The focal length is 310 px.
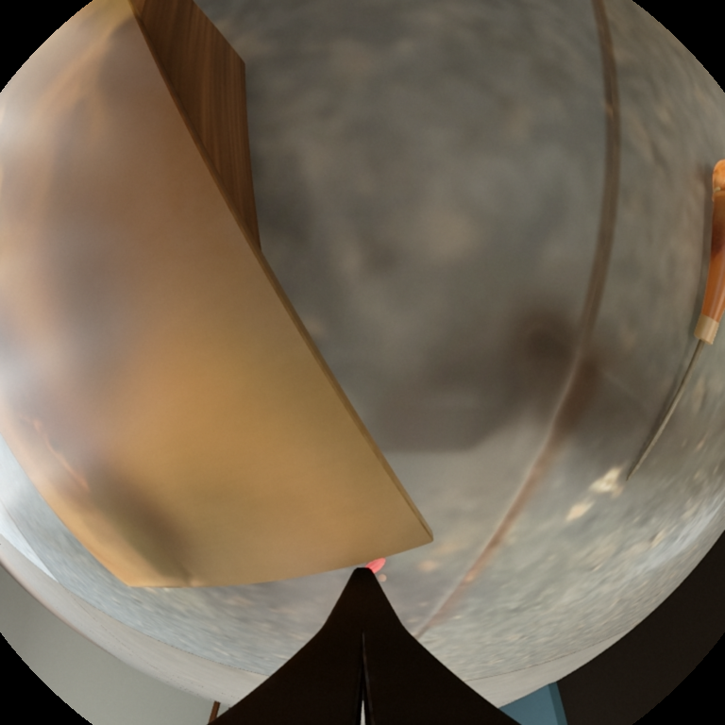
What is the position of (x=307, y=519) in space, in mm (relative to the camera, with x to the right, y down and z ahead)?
(-12, 35, 63)

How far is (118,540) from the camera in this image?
7.8cm

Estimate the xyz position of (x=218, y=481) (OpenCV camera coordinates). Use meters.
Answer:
(-0.032, 0.026, 0.061)

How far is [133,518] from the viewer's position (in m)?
0.070

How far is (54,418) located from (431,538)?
0.367 ft

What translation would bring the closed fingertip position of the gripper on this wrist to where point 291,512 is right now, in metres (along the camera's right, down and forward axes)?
(-0.016, -0.031, -0.014)

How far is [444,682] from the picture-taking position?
25mm

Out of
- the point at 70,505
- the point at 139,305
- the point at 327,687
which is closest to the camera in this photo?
the point at 327,687

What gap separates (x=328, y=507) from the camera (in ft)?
0.200

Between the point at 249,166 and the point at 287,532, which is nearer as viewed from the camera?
the point at 287,532

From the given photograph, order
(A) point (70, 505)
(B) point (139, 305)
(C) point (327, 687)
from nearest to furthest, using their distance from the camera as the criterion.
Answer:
(C) point (327, 687)
(B) point (139, 305)
(A) point (70, 505)

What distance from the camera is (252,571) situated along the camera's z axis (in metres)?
0.073

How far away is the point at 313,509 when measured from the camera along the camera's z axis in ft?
0.201

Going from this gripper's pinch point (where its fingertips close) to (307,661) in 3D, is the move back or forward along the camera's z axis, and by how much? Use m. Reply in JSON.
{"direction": "back", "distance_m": 0.044}

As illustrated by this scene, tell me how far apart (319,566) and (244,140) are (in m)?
0.157

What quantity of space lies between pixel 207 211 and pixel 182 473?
56 mm

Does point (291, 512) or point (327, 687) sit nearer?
point (327, 687)

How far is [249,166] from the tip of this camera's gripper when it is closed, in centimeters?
16.0

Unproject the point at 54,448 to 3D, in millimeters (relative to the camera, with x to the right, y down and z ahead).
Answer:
(-103, 29, 64)

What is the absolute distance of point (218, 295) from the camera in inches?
1.84

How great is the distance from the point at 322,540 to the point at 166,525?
48mm

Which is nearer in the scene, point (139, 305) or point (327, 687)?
point (327, 687)

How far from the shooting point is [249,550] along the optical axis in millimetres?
69

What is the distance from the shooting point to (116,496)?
6.7 cm

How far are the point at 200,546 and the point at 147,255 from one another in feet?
0.254

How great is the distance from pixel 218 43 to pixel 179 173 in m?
0.099
